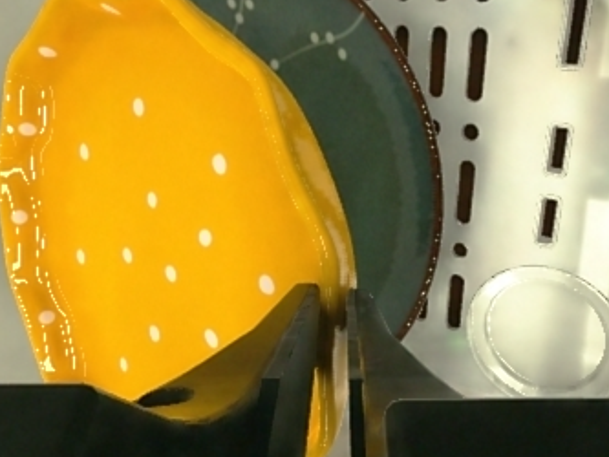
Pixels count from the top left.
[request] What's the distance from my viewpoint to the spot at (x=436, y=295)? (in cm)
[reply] 27.3 centimetres
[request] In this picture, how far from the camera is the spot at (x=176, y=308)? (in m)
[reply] 0.212 metres
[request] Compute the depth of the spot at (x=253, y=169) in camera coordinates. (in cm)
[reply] 17.0 centimetres
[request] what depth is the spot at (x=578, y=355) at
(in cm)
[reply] 24.4 centimetres
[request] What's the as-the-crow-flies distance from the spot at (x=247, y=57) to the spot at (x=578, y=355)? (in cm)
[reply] 20.4 centimetres
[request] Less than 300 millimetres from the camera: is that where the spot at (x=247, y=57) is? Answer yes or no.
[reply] yes
